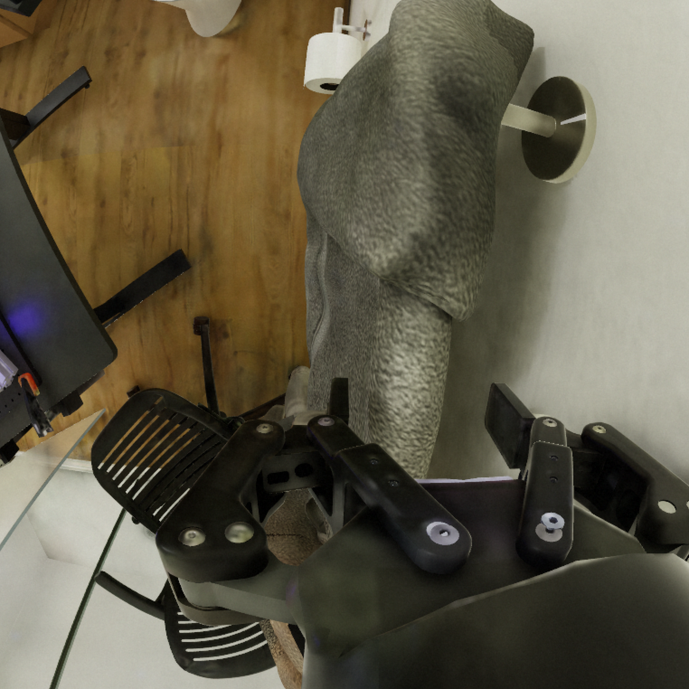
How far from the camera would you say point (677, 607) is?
25 millimetres

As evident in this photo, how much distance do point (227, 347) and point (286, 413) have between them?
56.2cm

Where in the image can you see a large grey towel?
[367,144]

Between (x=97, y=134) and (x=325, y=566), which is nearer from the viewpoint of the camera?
(x=325, y=566)

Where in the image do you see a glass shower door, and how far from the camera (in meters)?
(0, 508), 0.793 meters

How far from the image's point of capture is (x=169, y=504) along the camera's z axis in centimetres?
94.3

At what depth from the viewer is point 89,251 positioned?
1.129m

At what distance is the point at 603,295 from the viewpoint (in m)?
0.137

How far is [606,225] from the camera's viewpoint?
0.432 ft

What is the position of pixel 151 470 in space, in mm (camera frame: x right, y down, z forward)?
(-505, 331, 902)

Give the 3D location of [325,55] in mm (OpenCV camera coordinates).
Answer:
(-36, -540, 593)

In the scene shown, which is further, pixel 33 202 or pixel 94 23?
pixel 94 23

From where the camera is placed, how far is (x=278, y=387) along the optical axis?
4.514 feet

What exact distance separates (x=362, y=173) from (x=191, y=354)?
4.171ft

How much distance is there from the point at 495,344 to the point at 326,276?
17.2 cm

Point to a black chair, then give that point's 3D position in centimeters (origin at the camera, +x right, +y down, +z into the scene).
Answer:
(201, 416), at (-32.5, 16.3, 83.6)

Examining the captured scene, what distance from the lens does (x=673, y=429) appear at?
0.322 feet

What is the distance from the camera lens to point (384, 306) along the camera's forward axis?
0.161 m

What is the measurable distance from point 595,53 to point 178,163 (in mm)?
1256

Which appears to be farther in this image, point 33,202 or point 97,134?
point 97,134
